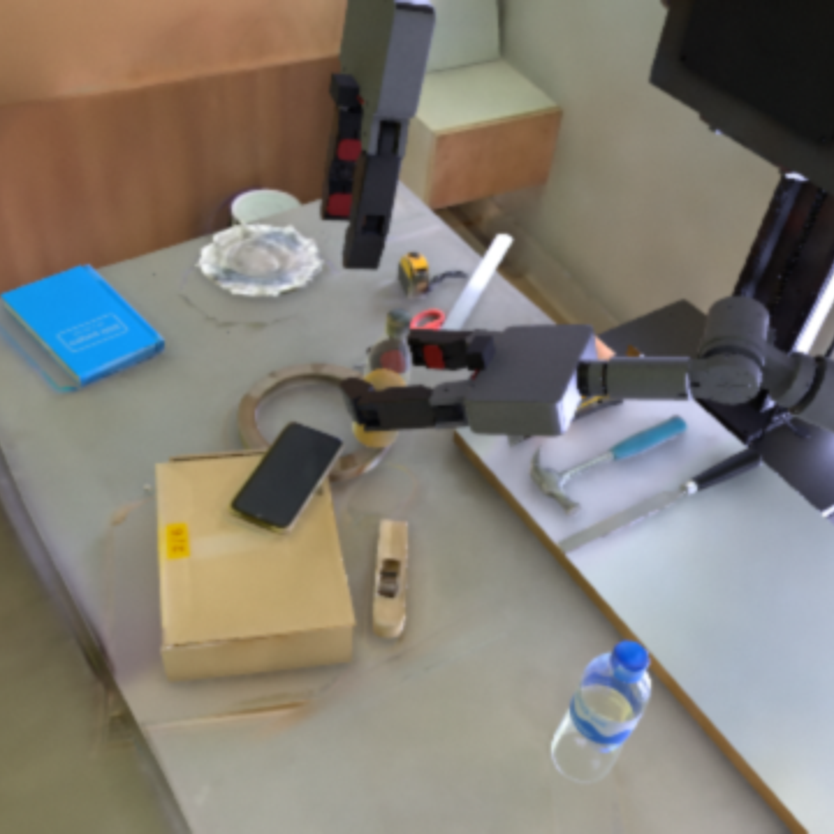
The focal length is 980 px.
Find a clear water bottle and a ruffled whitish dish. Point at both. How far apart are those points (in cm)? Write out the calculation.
Clear water bottle: at (591, 712), depth ≈ 91.3 cm
Ruffled whitish dish: at (251, 249), depth ≈ 160.1 cm
Difference in the image plane ≈ 68.5 cm
Depth difference = 160.1 − 91.3 = 68.8 cm
Straight-line distance = √(difference in the image plane² + depth difference²) = √(68.5² + 68.8²) = 97.1 cm
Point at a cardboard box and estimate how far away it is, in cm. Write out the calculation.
Location: (211, 601)
Edges: (160, 569), (342, 556)
Apparent span = √((342 − 160)² + (569 − 556)²) = 182 px
Actual span ≈ 20.0 cm
Depth = focal length × actual span / apparent span = 980 × 20.0 / 182 = 107.7 cm
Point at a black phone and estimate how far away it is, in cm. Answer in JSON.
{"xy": [304, 469], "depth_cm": 117.9}
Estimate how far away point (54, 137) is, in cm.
217.4
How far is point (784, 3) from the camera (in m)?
1.098
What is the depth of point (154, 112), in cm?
224.7
